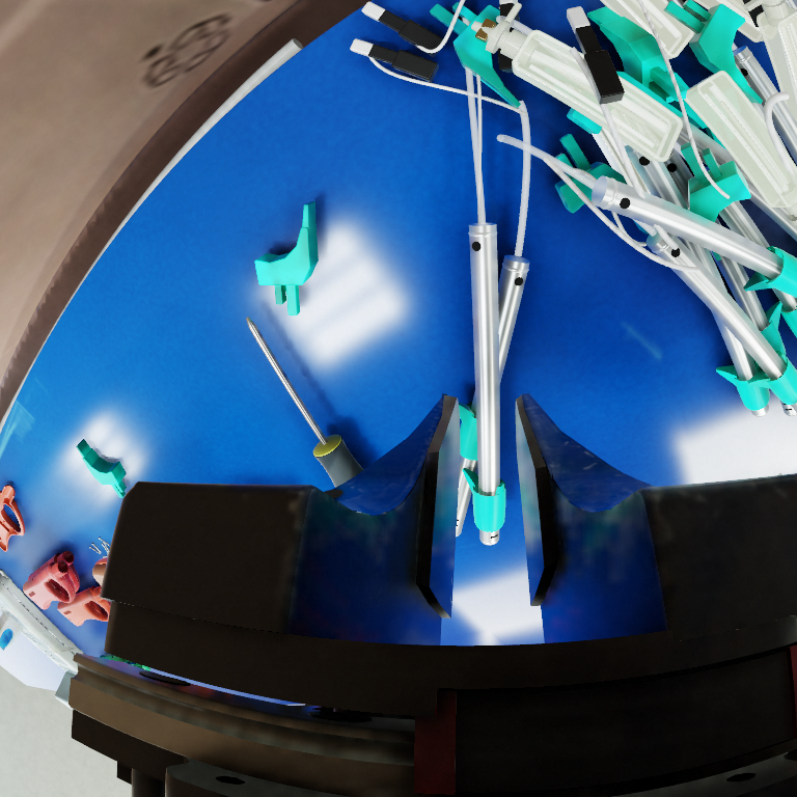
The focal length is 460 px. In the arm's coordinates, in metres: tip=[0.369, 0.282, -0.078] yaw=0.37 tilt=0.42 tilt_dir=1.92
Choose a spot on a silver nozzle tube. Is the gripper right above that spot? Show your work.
Silver nozzle tube: at (483, 280)
Going straight down, the gripper lands at: (483, 368)
Gap right in the picture: about 0.001 m
Gap up in the picture: about 0.030 m
Picture right, in the arm's axes = (cos(yaw), sin(yaw)) = (cos(0.37), sin(0.37)) = (0.932, 0.362)
Picture up, in the arm's axes = (-sin(yaw), cos(yaw)) = (-0.362, 0.932)
Move = gap right * picture right + gap up * picture up = 0.001 * (0.932, 0.362) + 0.030 * (-0.362, 0.932) = (-0.010, 0.028) m
Target = tip + move = (0.369, 0.282) + (-0.010, 0.028) = (0.359, 0.310) m
Distance to move = sqrt((-0.010)^2 + 0.028^2) = 0.030 m
Lined up (within 0.02 m)? 0.030 >= 0.02, so no
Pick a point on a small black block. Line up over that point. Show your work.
Small black block: at (379, 15)
Going straight down, the gripper lands at: (483, 368)
Gap right in the picture: about -0.026 m
Gap up in the picture: about 0.118 m
Picture right, in the arm's axes = (cos(yaw), sin(yaw)) = (cos(0.37), sin(0.37)) = (0.932, 0.362)
Picture up, in the arm's axes = (-sin(yaw), cos(yaw)) = (-0.362, 0.932)
Move = gap right * picture right + gap up * picture up = -0.026 * (0.932, 0.362) + 0.118 * (-0.362, 0.932) = (-0.067, 0.101) m
Target = tip + move = (0.369, 0.282) + (-0.067, 0.101) = (0.302, 0.383) m
Distance to move = sqrt((-0.067)^2 + 0.101^2) = 0.121 m
Lined up before the move (within 0.02 m)? 0.121 >= 0.02, so no
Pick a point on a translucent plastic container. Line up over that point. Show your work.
Translucent plastic container: at (773, 186)
Going straight down, the gripper lands at: (483, 368)
Gap right in the picture: about 0.093 m
Gap up in the picture: about 0.066 m
Picture right, in the arm's axes = (cos(yaw), sin(yaw)) = (cos(0.37), sin(0.37)) = (0.932, 0.362)
Picture up, in the arm's axes = (-sin(yaw), cos(yaw)) = (-0.362, 0.932)
Move = gap right * picture right + gap up * picture up = 0.093 * (0.932, 0.362) + 0.066 * (-0.362, 0.932) = (0.063, 0.095) m
Target = tip + move = (0.369, 0.282) + (0.063, 0.095) = (0.432, 0.377) m
Distance to move = sqrt(0.063^2 + 0.095^2) = 0.114 m
Lined up before the move (within 0.02 m)? 0.114 >= 0.02, so no
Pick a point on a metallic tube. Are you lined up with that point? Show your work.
Metallic tube: at (505, 302)
Going straight down, the gripper lands at: (483, 368)
Gap right in the picture: about 0.009 m
Gap up in the picture: about 0.020 m
Picture right, in the arm's axes = (cos(yaw), sin(yaw)) = (cos(0.37), sin(0.37)) = (0.932, 0.362)
Picture up, in the arm's axes = (-sin(yaw), cos(yaw)) = (-0.362, 0.932)
Move = gap right * picture right + gap up * picture up = 0.009 * (0.932, 0.362) + 0.020 * (-0.362, 0.932) = (0.001, 0.022) m
Target = tip + move = (0.369, 0.282) + (0.001, 0.022) = (0.370, 0.304) m
Distance to move = sqrt(0.001^2 + 0.022^2) = 0.022 m
Lined up (within 0.02 m)? 0.022 >= 0.02, so no
